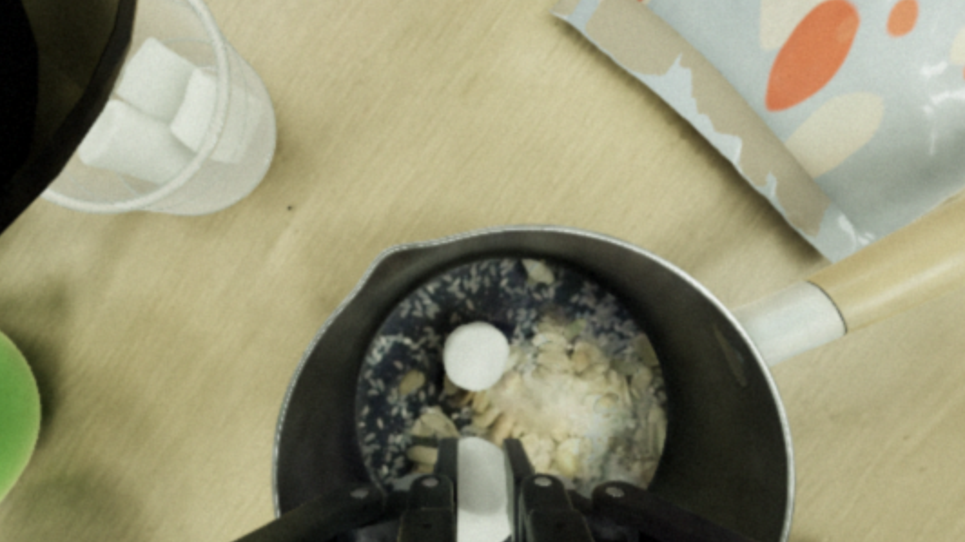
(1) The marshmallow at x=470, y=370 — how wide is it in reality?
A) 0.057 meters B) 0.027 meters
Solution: B
